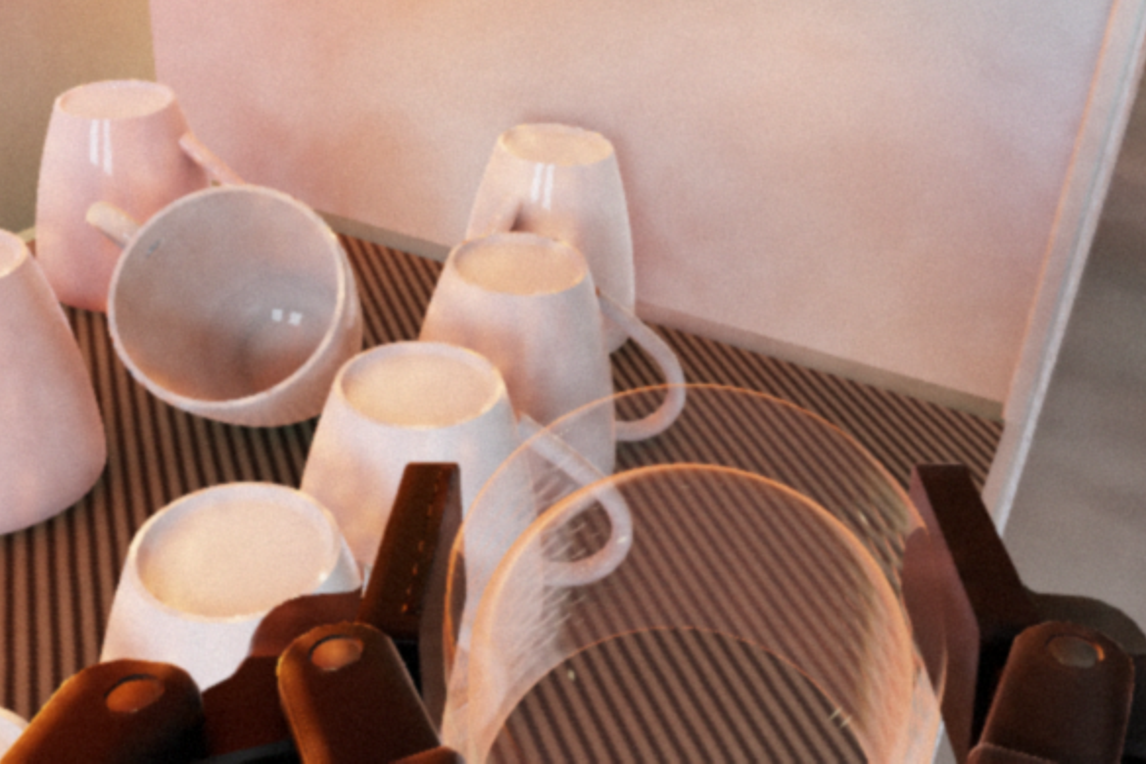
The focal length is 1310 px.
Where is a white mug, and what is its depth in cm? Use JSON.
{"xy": [249, 335], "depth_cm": 49.8}
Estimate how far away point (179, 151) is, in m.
0.55
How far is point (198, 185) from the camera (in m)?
0.56
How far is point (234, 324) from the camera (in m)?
0.49
